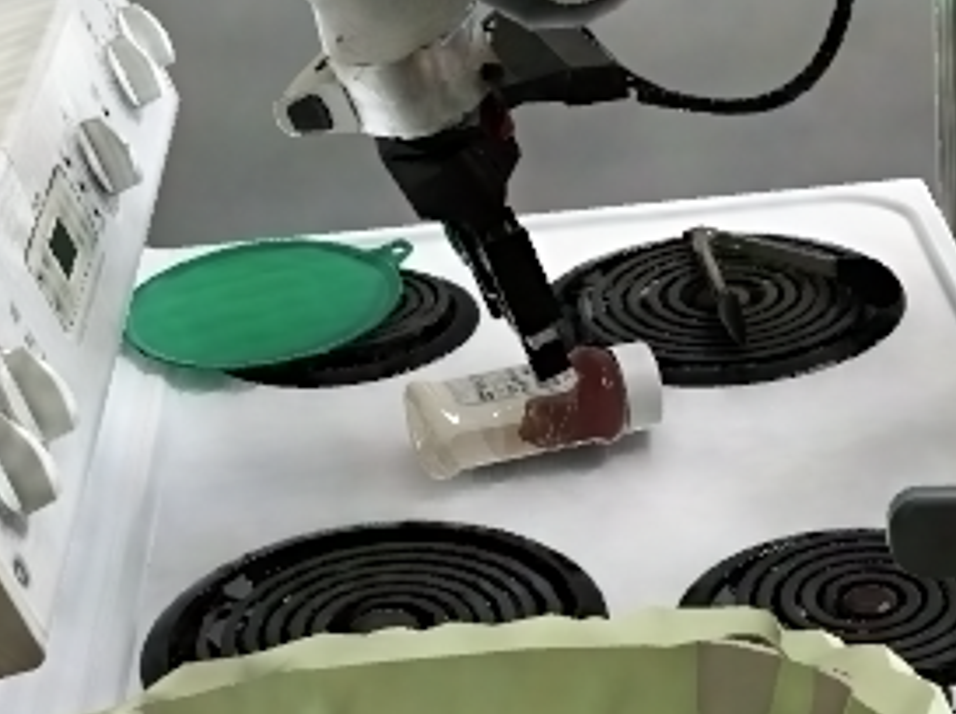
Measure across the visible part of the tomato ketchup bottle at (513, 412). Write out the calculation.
Physical size: about 13.5 cm
Edges: (409, 434), (626, 389)
Size in the image = sqrt((626 - 409)^2 + (434 - 389)^2) = 222 px
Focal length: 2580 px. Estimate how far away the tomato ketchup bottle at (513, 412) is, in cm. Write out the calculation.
Distance from the camera = focal length * physical size / size in the image = 2580 * 13.5 / 222 = 156.9 cm
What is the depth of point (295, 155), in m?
2.099
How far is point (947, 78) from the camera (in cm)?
209.5
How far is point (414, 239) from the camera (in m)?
1.870
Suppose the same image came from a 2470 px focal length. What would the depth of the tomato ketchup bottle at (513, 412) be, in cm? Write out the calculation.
Distance from the camera = focal length * physical size / size in the image = 2470 * 13.5 / 222 = 150.2 cm
